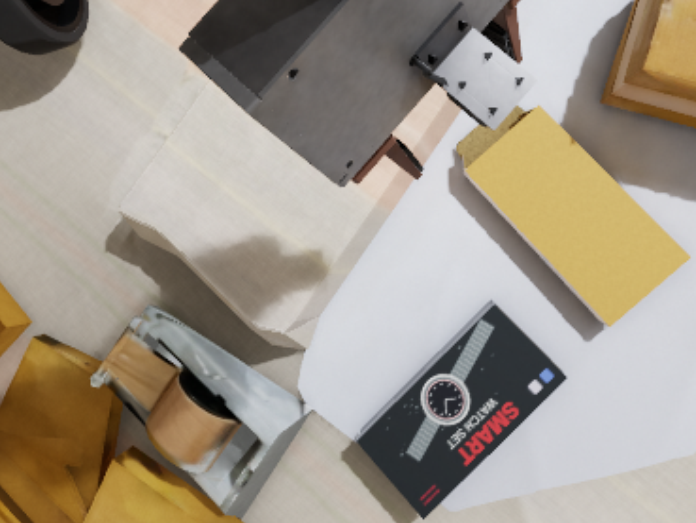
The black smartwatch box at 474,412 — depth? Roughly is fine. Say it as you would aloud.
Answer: sixty-three centimetres
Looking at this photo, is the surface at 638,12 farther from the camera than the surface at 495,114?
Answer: yep
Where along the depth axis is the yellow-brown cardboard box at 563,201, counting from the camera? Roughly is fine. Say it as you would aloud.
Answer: sixty-one centimetres
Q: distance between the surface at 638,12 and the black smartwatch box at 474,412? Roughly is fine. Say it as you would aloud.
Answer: forty-one centimetres
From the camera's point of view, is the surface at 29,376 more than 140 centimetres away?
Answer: nope
